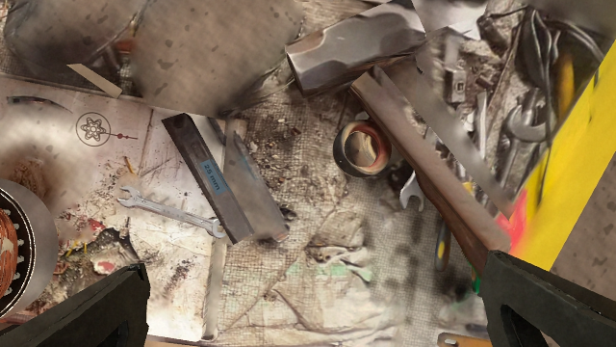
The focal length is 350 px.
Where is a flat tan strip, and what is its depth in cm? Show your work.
Position in the image: (111, 87)
Endpoints: (74, 64), (120, 94)
Span in the image = √((120 - 74)² + (94 - 64)²) = 55 px
Real span ≈ 5.8 cm
Distance = focal length × real span / span in the image = 350 × 5.8 / 55 = 36.9 cm
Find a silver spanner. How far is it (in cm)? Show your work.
Position in the image: (185, 217)
Endpoints: (130, 197), (217, 229)
Span in the image = √((217 - 130)² + (229 - 197)²) = 93 px
Real span ≈ 9.3 cm
Distance = focal length × real span / span in the image = 350 × 9.3 / 93 = 35.0 cm
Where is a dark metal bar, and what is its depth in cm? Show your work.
Position in the image: (221, 200)
Endpoints: (174, 115), (245, 238)
Span in the image = √((245 - 174)² + (238 - 115)²) = 142 px
Real span ≈ 13.7 cm
Distance = focal length × real span / span in the image = 350 × 13.7 / 142 = 33.8 cm
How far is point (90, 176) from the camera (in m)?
0.361
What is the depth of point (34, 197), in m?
0.328
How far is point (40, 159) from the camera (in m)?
0.361
